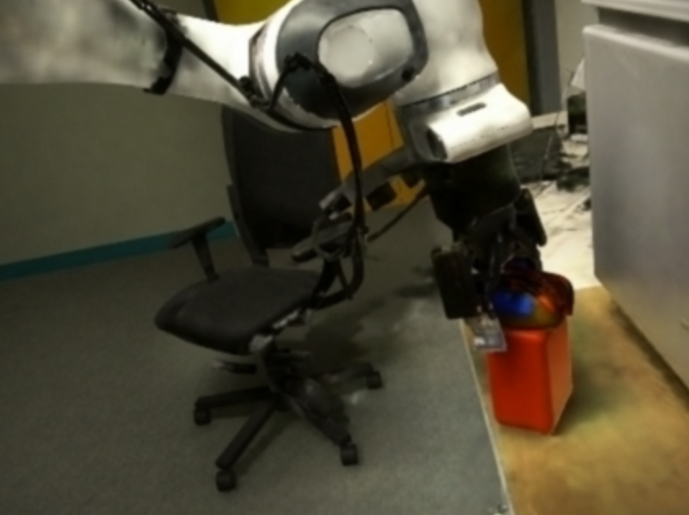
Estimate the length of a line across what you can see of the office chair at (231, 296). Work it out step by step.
True span: about 64.8 cm
Endpoints: (155, 312), (363, 269)
Span in pixels = sqrt((363 - 155)^2 + (312 - 269)^2) = 212 px
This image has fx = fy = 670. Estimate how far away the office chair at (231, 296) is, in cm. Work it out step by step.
Distance from the camera = focal length * true span / span in pixels = 670 * 64.8 / 212 = 204.8 cm
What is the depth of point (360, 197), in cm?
39.5
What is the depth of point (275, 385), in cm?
209.9
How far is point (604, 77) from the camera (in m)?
0.61
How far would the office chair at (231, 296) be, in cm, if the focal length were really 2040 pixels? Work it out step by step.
Distance from the camera = focal length * true span / span in pixels = 2040 * 64.8 / 212 = 623.5 cm
